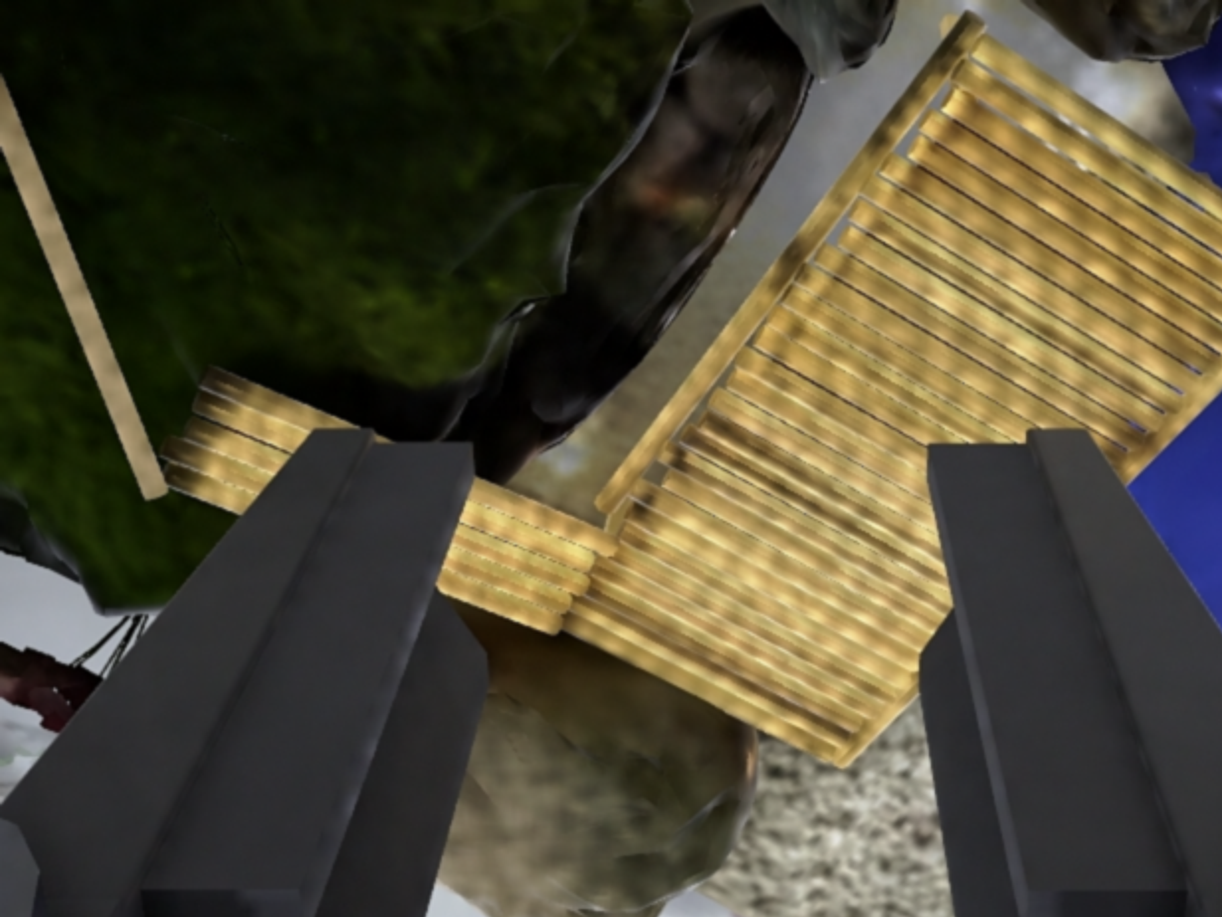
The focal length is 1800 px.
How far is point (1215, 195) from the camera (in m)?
0.207
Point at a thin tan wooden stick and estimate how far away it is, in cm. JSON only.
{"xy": [18, 151], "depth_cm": 19.6}
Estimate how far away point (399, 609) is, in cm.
11.0
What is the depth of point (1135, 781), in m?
0.093
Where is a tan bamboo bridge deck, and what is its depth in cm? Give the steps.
Position in the image: (763, 605)
Endpoints: (624, 659), (1144, 138)
Size in pixels = √((1144 − 624)² + (659 − 138)²) = 736 px
Actual size ≈ 9.8 cm
Distance = focal length × actual size / size in pixels = 1800 × 9.8 / 736 = 24.0 cm
